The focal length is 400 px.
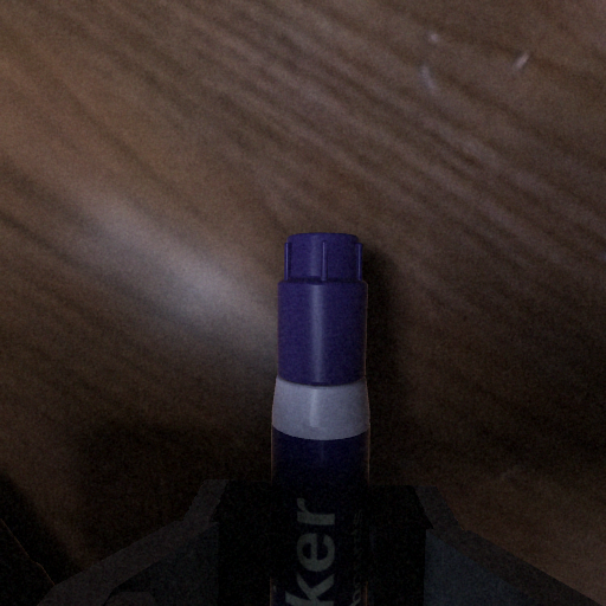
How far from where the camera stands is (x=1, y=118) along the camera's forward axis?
0.336 ft

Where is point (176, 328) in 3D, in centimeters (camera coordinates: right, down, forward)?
(-3.3, 0.7, 10.4)

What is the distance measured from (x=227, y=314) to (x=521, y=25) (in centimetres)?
10.2

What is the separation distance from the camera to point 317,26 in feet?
0.324

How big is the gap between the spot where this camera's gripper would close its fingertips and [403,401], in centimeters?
3.4

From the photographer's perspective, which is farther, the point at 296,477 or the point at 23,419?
the point at 23,419

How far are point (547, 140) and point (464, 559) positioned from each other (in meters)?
0.095

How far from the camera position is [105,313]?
10.4 cm

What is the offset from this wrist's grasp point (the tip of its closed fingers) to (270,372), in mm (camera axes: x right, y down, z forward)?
(-12, -27, 18)

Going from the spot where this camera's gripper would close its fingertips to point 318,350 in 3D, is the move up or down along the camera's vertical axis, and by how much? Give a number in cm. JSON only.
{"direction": "up", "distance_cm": 3.7}

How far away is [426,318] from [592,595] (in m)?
0.085

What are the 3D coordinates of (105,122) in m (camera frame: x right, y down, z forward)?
(-0.050, -0.046, 0.102)

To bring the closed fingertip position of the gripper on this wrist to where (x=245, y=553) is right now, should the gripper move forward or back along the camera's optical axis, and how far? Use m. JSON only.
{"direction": "back", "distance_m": 0.019}

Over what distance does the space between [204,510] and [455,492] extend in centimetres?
6.8

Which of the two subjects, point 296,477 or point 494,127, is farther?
point 494,127

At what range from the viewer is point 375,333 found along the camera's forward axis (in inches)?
4.03

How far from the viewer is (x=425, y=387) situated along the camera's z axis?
0.337 ft

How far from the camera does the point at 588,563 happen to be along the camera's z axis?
0.104 m

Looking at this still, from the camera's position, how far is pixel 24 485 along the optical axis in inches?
4.24

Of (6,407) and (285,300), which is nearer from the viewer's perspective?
(285,300)

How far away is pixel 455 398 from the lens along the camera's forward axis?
0.337ft

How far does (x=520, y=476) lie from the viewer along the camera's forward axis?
10.3cm

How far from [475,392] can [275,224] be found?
0.067 metres

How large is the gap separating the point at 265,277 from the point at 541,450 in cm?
8.4

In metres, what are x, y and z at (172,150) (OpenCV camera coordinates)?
(-0.033, -0.039, 0.101)
